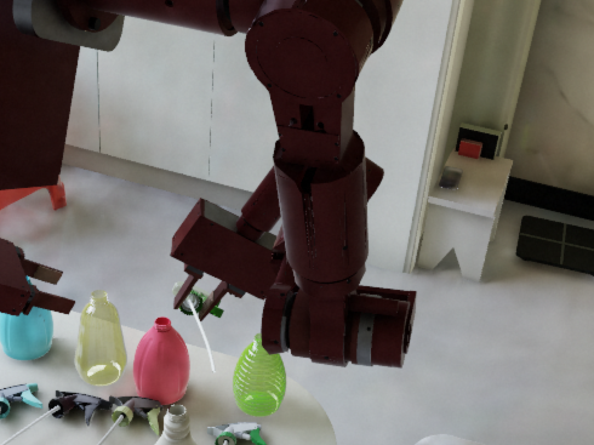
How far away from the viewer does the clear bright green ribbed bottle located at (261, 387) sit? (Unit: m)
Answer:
approximately 1.42 meters
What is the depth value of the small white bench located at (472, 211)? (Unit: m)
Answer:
approximately 2.47 meters
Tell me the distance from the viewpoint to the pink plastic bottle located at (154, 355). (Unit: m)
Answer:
approximately 1.41 meters
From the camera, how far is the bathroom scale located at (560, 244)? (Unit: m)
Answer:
approximately 2.79 meters
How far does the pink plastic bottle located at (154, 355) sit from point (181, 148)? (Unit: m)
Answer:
approximately 1.43 meters
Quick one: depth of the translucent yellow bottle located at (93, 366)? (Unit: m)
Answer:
approximately 1.45 meters
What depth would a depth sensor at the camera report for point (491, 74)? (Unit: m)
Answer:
approximately 2.66 meters
